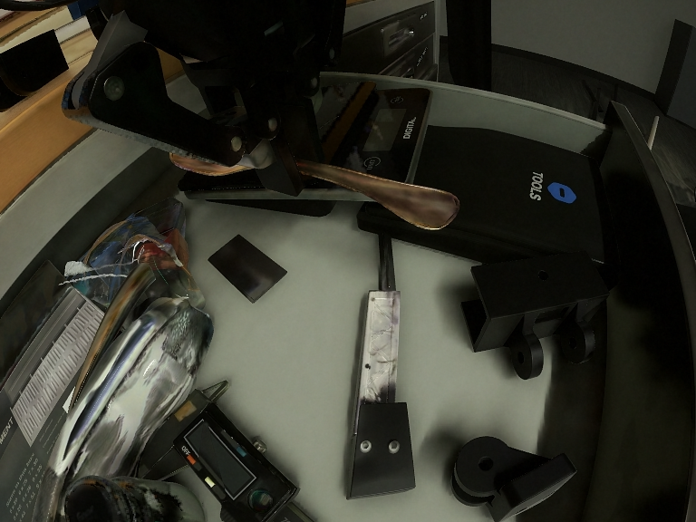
Estimate how far from the lens the metal bar at <373, 447> is. Measure in m. Roughly is fine. -> 0.13 m.
Please report the distance between the lens and the flat dark rectangle at <234, 266>. Measure in m. Roughly is fine. -> 0.22 m.
At what distance from the camera does the plastic bag at <111, 402> appear, in m? Roughly is fine. -> 0.12 m.
What distance is the spoon at <420, 212> from the camera at, in m? Roughly is fine. -> 0.14 m.
0.4 m — is the surface at <301, 237> closer than that to the camera? Write 1 for yes and 0 for no. -> 1
what's the real distance the flat dark rectangle at <234, 266> to the spoon at <420, 212>
Measure in m. Roughly is fine. -> 0.14 m.
How far away does the surface at <544, 428> sit from the point where this was shot, in m? Roughly is fine. -> 0.13 m.
